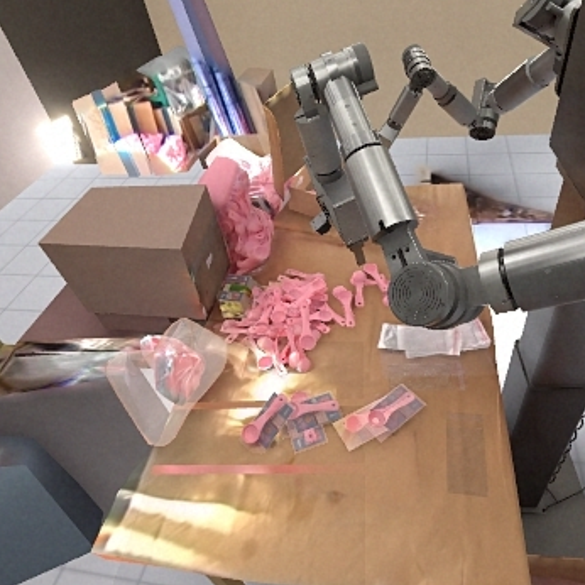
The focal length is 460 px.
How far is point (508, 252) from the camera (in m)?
0.492
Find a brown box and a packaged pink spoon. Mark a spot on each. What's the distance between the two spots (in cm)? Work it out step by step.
Brown box: at (102, 242), depth ≈ 94.8 cm
Packaged pink spoon: at (359, 433), depth ≈ 87.2 cm
Offset across the image ≈ 64.5 cm
Depth offset = 94.8 - 87.2 = 7.6 cm
Straight-line distance = √(offset across the image² + depth offset²) = √(64.5² + 7.6²) = 64.9 cm
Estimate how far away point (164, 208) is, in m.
1.016
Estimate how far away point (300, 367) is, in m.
1.005
